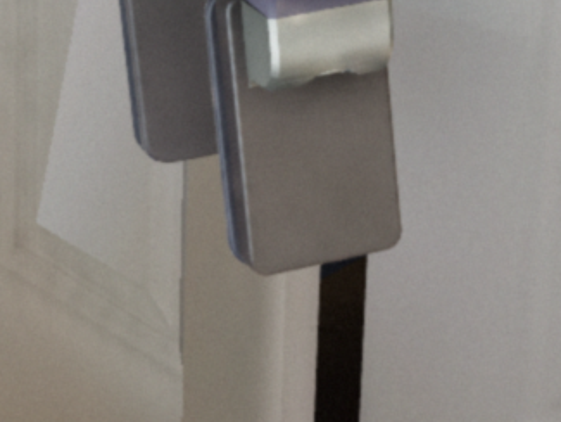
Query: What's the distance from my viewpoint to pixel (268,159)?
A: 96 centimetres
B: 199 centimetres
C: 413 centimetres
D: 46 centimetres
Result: D
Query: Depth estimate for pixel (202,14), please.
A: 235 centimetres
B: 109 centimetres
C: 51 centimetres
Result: C
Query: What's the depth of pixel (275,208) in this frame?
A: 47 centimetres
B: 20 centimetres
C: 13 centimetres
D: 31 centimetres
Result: A
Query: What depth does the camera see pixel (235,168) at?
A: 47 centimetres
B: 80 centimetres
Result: A
